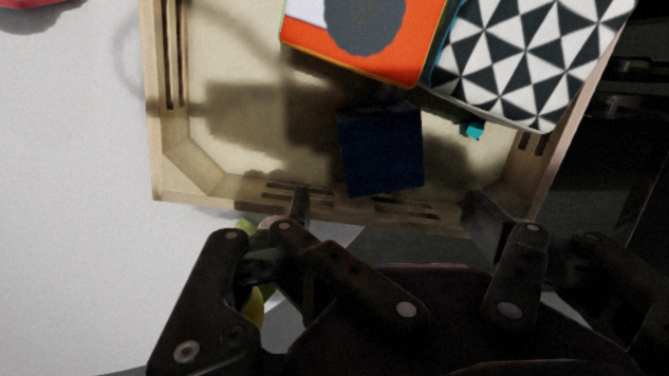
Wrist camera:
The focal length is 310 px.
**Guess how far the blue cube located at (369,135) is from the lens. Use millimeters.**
about 208 millimeters

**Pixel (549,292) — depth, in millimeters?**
about 1285 millimeters

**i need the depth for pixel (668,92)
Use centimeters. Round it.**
about 99 centimeters

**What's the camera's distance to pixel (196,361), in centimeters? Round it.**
about 7 centimeters

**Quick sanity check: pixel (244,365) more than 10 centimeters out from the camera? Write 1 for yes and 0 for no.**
0

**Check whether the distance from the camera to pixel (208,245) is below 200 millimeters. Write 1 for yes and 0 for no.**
1

